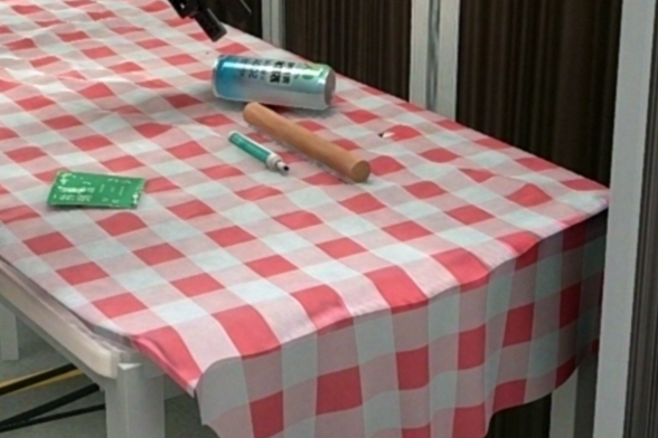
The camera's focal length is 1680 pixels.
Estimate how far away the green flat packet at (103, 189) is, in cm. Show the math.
Physical size ~ 9.6 cm
Edge pixels: (51, 187), (142, 191)
Size in pixels = sqrt((142 - 51)**2 + (191 - 187)**2) = 91 px
Distance = focal length * physical size / size in pixels = 1680 * 9.6 / 91 = 177.2 cm
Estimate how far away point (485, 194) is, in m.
1.851
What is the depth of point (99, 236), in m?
1.714
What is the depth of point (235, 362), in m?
1.525
